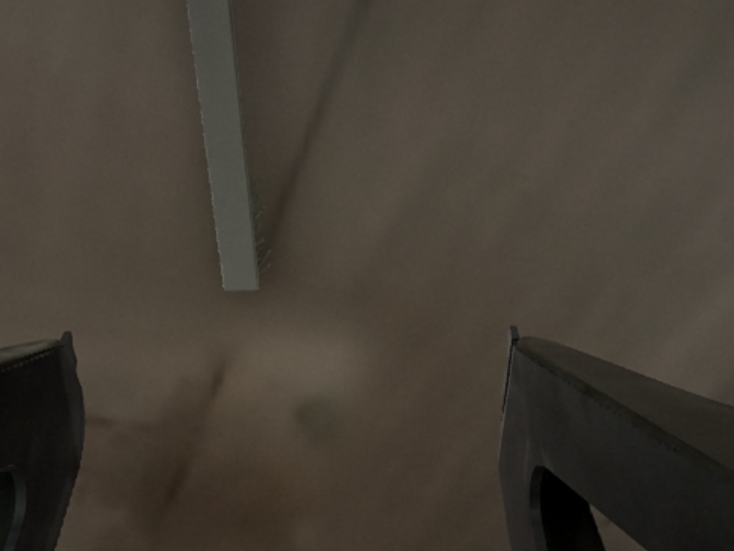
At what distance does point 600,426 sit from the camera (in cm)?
6.2

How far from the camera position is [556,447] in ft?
0.238

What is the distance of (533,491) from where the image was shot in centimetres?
8.1

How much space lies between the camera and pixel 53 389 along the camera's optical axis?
0.088 m

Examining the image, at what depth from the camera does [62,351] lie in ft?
0.300

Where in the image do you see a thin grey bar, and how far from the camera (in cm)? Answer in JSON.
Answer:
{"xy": [227, 170], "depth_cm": 22.5}

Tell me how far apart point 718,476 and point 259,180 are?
20.3 cm

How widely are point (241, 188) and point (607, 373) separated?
0.558 ft

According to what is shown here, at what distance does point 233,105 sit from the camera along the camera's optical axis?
8.44 inches

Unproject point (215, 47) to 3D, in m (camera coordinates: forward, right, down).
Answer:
(0.206, -0.039, -0.059)

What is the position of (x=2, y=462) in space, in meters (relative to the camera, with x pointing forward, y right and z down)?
(0.076, -0.036, 0.018)

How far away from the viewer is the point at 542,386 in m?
0.077

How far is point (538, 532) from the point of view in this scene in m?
0.080

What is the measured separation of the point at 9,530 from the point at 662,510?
0.066 metres
